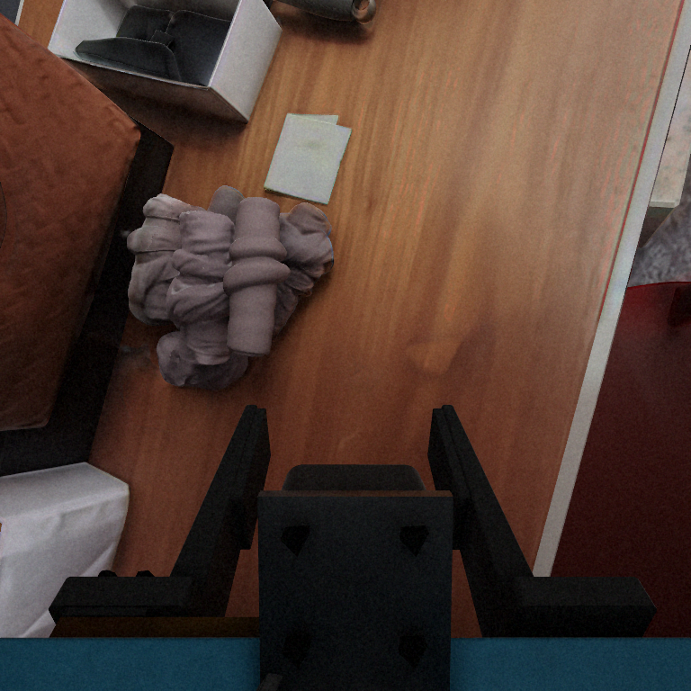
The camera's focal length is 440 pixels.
What's the camera's distance to the rolled mauve-grey cloth at pixel <246, 315>, in inches? Number only.
Answer: 12
Please tell me the depth of the pale folded cloth at pixel <309, 165> as seen from the camera. Measure in inches. Number only.
Answer: 15
Check whether the surface at <591, 180> lies at a greater depth than the surface at <159, 682>. (Y/N)
Answer: Y
Could you figure out which of the surface at <613, 671> and the surface at <620, 392> is farther away?
Answer: surface at <620, 392>
